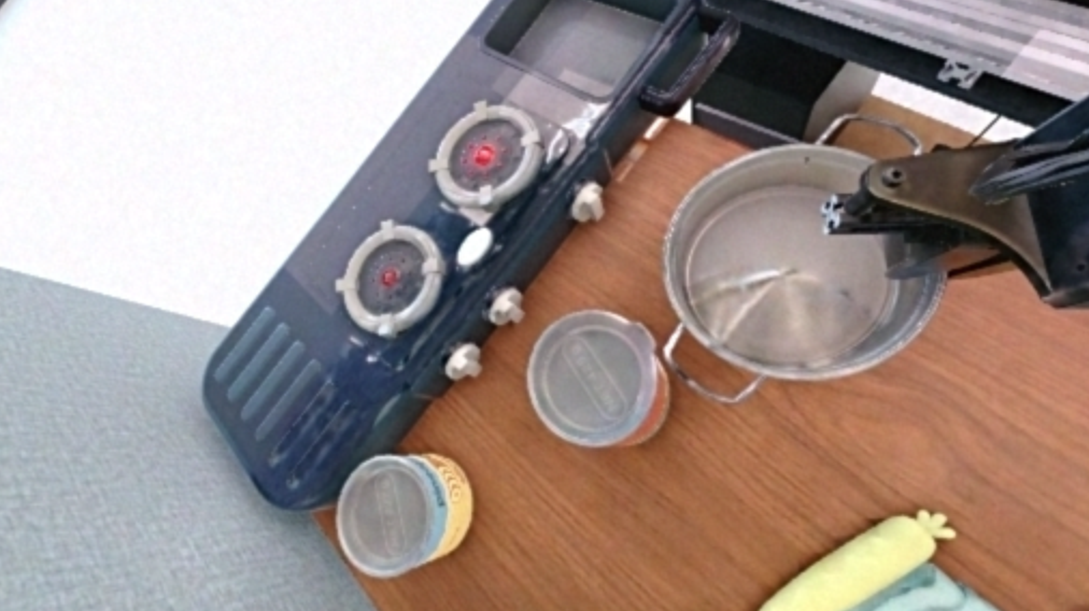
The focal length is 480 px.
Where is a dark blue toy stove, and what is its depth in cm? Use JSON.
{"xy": [541, 166], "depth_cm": 32.9}
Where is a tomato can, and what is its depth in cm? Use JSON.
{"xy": [586, 401], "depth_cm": 24.5}
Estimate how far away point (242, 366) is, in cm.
37.9
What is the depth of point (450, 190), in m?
0.341
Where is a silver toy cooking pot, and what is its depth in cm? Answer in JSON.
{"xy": [745, 246], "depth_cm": 23.2}
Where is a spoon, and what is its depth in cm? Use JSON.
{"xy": [829, 594], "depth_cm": 23.6}
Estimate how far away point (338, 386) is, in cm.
34.0
